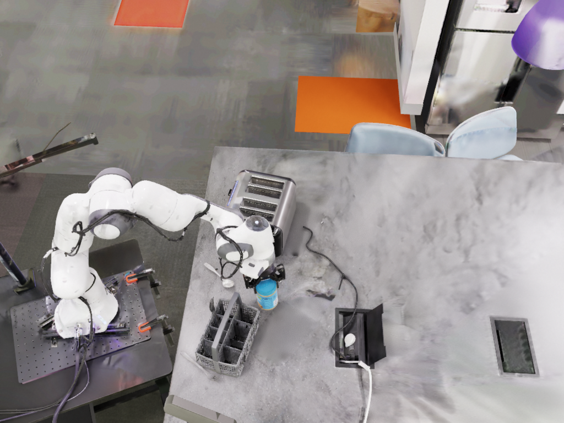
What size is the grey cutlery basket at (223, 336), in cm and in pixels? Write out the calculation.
True span ≈ 25.4 cm
Opposite edges: (214, 371), (241, 301)
Span in pixels = sqrt((241 - 214)^2 + (371 - 301)^2) = 75 px
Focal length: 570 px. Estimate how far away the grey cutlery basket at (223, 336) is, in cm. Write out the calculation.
Distance = focal length * true span / span in pixels = 570 * 25.4 / 75 = 193.0 cm
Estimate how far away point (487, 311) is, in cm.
208.4
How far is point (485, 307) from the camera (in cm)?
209.5
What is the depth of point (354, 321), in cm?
207.3
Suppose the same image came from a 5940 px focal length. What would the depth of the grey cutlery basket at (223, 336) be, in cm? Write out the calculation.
Distance = focal length * true span / span in pixels = 5940 * 25.4 / 75 = 2011.7 cm
